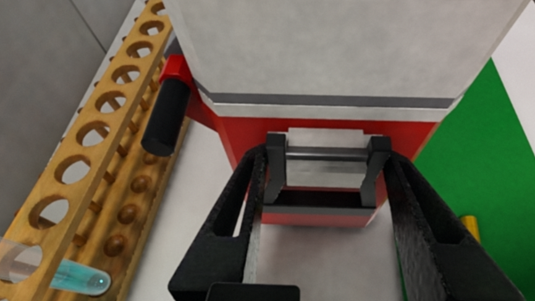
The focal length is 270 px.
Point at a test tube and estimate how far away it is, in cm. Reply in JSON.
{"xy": [2, 263], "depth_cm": 12.8}
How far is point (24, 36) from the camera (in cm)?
26.0
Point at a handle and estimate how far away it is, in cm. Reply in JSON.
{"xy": [374, 160], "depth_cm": 11.5}
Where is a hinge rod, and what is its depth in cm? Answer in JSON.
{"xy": [165, 104], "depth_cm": 10.6}
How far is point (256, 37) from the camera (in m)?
0.09
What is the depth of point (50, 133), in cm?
29.4
